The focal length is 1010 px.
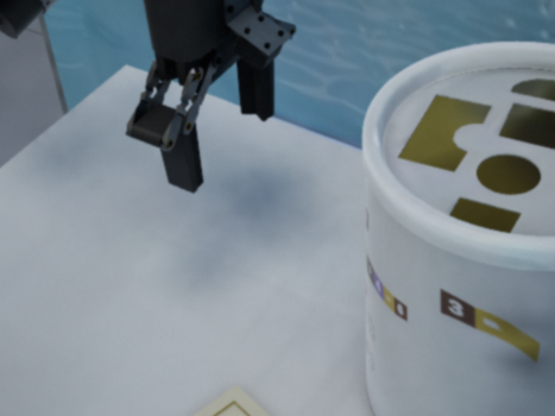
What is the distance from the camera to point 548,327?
525mm

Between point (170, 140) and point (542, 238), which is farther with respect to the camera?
point (170, 140)

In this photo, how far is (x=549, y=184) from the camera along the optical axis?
53.5 centimetres

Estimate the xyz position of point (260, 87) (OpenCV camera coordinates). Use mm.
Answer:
(-12, -88, 732)

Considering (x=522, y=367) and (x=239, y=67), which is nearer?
(x=522, y=367)

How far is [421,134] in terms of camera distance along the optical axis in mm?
642

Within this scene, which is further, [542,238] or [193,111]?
[193,111]

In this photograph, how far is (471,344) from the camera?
546 millimetres

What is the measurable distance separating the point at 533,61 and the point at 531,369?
0.187 m

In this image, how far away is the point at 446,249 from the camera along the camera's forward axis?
0.508m

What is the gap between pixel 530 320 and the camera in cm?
52.2

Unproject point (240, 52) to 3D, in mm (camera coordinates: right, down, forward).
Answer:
(-24, -99, 646)

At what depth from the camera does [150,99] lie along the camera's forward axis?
2.154 feet

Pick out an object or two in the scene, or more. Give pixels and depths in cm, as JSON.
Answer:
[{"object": "white shape sorter bucket", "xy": [461, 357], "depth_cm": 55.6}, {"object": "white bucket lid", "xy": [543, 231], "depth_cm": 50.9}]

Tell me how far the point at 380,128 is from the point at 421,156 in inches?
3.68

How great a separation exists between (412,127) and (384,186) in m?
0.066

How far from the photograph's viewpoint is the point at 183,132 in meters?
0.651

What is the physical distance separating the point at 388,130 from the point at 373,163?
0.154 feet
